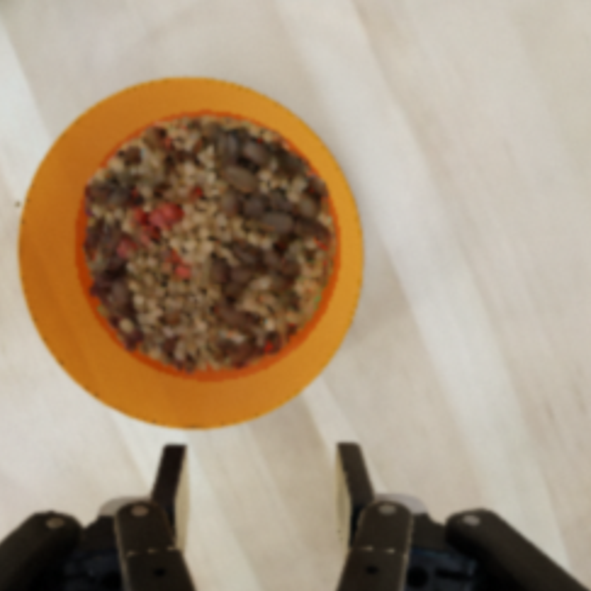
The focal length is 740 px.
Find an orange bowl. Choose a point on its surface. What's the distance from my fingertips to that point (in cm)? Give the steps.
Where the fingertips would meet: pixel (262, 471), depth ≈ 20.9 cm
Orange bowl: pixel (137, 380), depth ≈ 27.5 cm
Forward = object depth - fingertip depth = 27.5 - 20.9 = 6.6 cm
Right of the fingertips ≈ -4.6 cm
Down from the fingertips ≈ -2.3 cm
Straight-line distance = √(forward² + right² + down²) = √(6.6² + (-4.6)² + (-2.3)²) = 8.4 cm
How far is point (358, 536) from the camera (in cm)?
15.2
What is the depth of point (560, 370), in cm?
27.7
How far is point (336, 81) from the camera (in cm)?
26.5
